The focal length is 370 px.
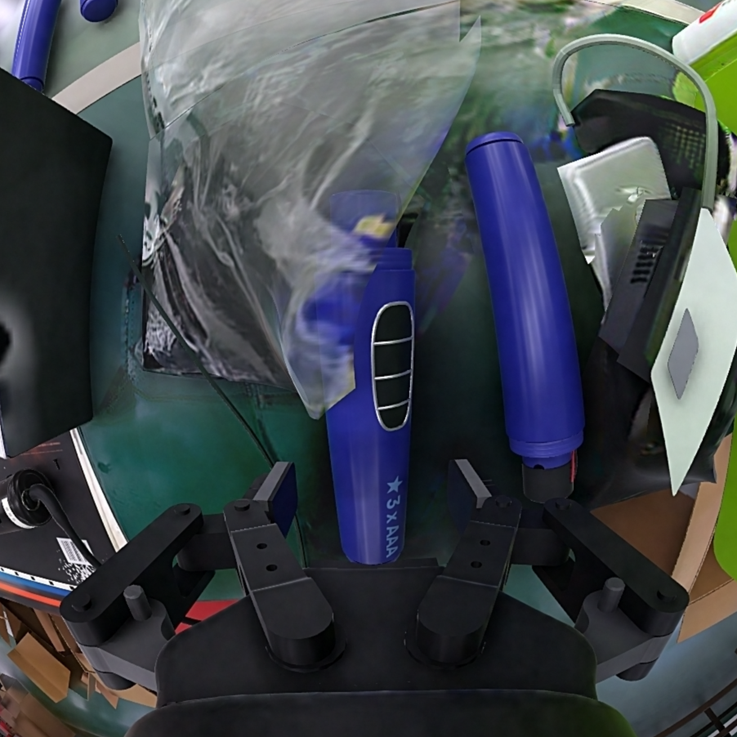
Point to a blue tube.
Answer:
(538,311)

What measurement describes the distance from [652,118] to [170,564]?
0.27m

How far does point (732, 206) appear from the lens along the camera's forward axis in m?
0.09

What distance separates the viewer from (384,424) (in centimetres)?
14.2

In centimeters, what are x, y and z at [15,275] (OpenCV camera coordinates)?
(-16.1, -4.2, 11.3)

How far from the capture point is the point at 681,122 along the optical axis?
114 millimetres

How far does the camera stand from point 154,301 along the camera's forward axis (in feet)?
0.50

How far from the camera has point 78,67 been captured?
0.16 meters

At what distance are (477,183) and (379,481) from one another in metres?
0.14

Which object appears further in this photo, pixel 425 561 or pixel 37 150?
pixel 37 150

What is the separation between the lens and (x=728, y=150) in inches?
3.76

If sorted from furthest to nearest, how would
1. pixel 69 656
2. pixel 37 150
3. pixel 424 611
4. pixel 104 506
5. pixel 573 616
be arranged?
pixel 69 656 > pixel 104 506 > pixel 37 150 > pixel 573 616 > pixel 424 611

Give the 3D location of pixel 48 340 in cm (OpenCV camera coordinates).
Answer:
(-16.3, -1.4, 14.2)

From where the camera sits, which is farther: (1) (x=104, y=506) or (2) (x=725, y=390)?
(1) (x=104, y=506)

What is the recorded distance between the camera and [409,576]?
75 millimetres

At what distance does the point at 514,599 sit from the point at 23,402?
207 mm

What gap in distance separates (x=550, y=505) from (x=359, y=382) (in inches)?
3.10

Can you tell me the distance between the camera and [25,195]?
10.7cm
